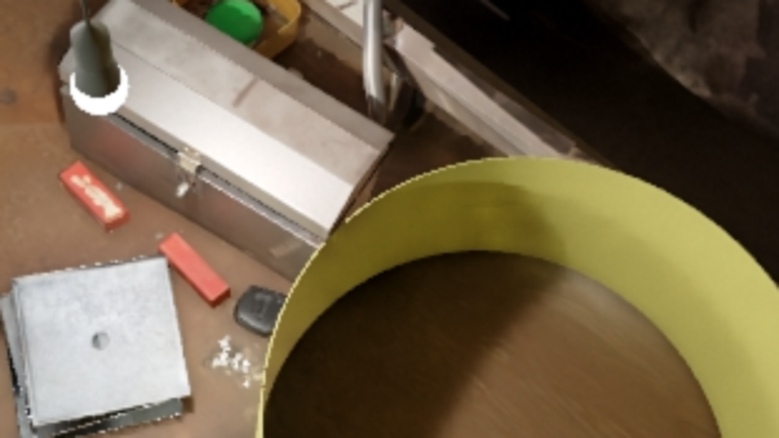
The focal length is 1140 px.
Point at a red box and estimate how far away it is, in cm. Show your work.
Location: (88, 186)
Edges: (66, 170), (121, 224)
Size in the image = √((121 - 66)² + (224 - 170)²) = 77 px
Physical size ≈ 12.3 cm
Distance = focal length × physical size / size in the image = 1140 × 12.3 / 77 = 182.1 cm
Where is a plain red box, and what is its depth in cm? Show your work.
Location: (189, 264)
Edges: (164, 240), (224, 300)
Size in the image = √((224 - 164)² + (300 - 240)²) = 85 px
Physical size ≈ 13.4 cm
Distance = focal length × physical size / size in the image = 1140 × 13.4 / 85 = 179.7 cm
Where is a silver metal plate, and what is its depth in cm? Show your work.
Location: (66, 394)
Edges: (22, 353), (180, 326)
Size in the image = √((180 - 22)² + (353 - 326)²) = 160 px
Physical size ≈ 23.3 cm
Distance = focal length × physical size / size in the image = 1140 × 23.3 / 160 = 166.0 cm
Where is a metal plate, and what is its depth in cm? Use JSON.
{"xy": [8, 314], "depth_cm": 172.2}
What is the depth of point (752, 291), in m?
1.596
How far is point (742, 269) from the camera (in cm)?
158.9
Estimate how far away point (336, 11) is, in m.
1.958
